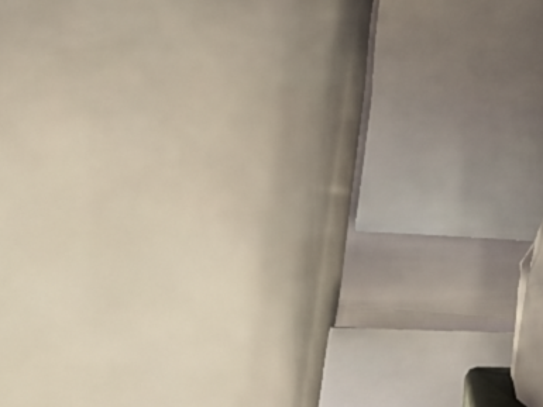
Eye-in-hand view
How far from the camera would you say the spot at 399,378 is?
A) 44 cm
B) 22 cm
B) 22 cm
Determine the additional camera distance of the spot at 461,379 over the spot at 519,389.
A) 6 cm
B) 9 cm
A) 6 cm
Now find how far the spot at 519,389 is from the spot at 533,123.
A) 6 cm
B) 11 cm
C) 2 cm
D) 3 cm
A) 6 cm
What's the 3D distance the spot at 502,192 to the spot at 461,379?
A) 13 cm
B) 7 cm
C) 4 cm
C) 4 cm
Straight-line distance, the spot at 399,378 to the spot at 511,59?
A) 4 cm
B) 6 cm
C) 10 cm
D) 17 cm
B) 6 cm
